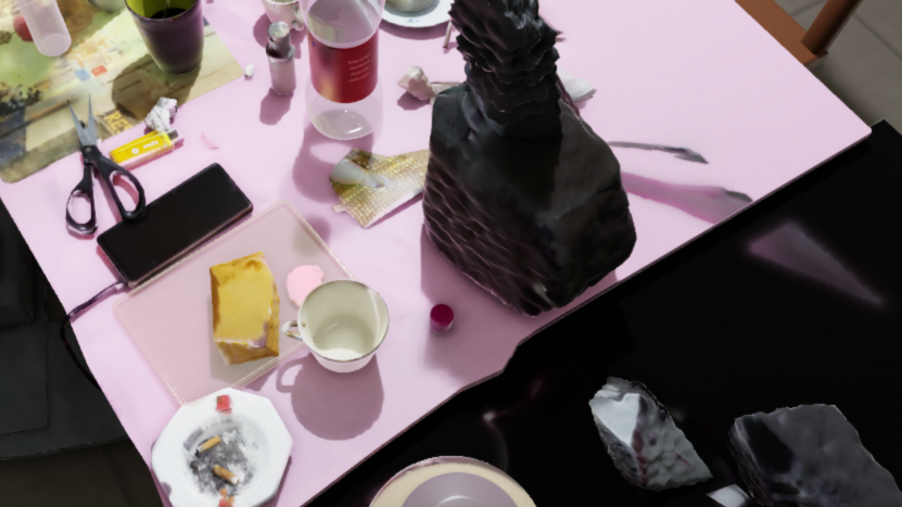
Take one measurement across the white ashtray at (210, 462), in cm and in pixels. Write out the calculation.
Real size ≈ 13.1 cm
Edge pixels: (164, 490), (281, 420)
Apparent size = √((281 - 164)² + (490 - 420)²) = 136 px
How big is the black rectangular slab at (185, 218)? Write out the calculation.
Real size ≈ 16.5 cm
Edge pixels: (113, 264), (237, 186)
Apparent size = √((237 - 113)² + (264 - 186)²) = 146 px
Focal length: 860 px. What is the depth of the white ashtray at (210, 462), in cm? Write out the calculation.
Depth = focal length × real size / apparent size = 860 × 13.1 / 136 = 82.8 cm
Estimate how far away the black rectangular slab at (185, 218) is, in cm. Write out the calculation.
Depth = focal length × real size / apparent size = 860 × 16.5 / 146 = 97.2 cm
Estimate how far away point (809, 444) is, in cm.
83.0
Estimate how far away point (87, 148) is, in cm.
100.9
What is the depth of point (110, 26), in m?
1.104
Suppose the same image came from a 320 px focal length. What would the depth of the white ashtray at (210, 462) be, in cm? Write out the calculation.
Depth = focal length × real size / apparent size = 320 × 13.1 / 136 = 30.8 cm
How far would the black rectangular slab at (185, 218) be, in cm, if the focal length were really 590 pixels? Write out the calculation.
Depth = focal length × real size / apparent size = 590 × 16.5 / 146 = 66.7 cm
